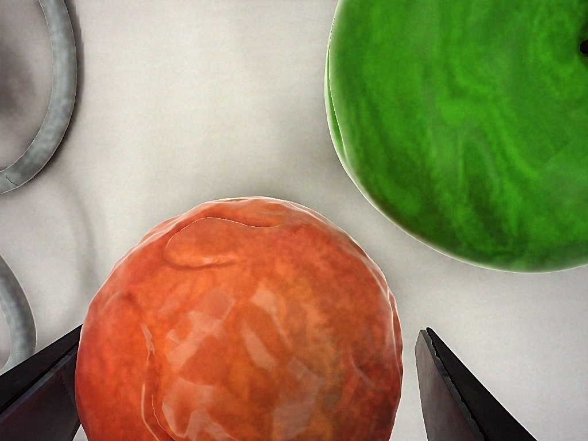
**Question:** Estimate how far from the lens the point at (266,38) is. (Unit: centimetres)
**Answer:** 12.1 cm

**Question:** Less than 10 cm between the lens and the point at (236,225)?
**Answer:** yes

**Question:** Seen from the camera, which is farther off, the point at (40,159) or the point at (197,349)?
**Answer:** the point at (40,159)

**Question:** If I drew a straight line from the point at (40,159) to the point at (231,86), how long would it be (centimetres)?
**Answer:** 6.7 cm

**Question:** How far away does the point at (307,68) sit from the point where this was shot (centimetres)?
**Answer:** 12.2 cm

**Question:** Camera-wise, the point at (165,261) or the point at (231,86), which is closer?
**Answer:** the point at (165,261)

